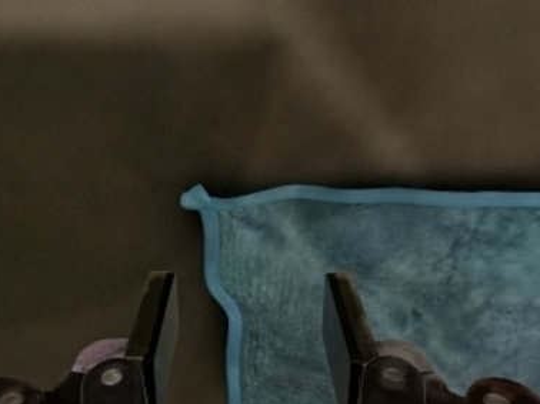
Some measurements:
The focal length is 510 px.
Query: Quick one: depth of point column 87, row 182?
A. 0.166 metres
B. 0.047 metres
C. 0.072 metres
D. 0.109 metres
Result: A.
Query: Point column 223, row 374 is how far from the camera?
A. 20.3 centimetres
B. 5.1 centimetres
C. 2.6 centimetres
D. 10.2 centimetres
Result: A.
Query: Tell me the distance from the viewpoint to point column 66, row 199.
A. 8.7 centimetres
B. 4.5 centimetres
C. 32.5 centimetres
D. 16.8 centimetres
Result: D.
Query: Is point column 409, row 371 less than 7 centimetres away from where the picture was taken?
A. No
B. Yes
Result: A.
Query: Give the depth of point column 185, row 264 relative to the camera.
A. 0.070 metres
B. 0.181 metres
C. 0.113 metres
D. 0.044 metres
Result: B.
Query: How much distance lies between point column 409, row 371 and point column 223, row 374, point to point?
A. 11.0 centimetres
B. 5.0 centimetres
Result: A.
